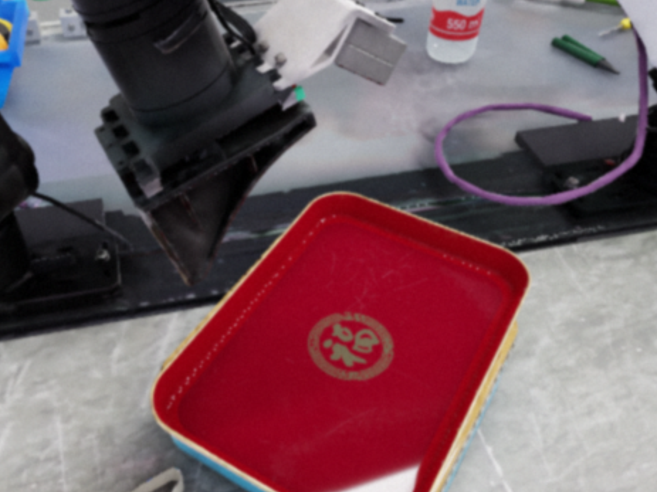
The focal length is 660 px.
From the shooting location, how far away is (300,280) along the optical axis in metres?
0.472

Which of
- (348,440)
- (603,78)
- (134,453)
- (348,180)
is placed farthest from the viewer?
(603,78)

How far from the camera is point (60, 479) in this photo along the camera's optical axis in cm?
42.2

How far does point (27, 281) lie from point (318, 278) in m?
0.239

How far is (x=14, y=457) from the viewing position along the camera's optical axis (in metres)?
0.431

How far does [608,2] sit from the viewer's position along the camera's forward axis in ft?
3.194

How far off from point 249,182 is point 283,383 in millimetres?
134

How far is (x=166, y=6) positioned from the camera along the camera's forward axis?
280 millimetres

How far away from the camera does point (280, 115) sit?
0.338 meters

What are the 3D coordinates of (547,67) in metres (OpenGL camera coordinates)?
(0.265, 0.218, -0.854)

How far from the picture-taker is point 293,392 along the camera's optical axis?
404mm

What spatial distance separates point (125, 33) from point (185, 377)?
0.698 feet

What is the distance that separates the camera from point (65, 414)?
18.03 inches

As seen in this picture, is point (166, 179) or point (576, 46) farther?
point (576, 46)

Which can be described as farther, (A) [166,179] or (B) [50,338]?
(B) [50,338]

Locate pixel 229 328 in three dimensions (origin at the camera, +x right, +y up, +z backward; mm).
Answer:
(-67, -55, -435)

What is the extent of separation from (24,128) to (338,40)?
0.522 m

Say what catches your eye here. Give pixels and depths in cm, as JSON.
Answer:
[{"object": "dark red tray", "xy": [352, 396], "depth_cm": 40.5}]
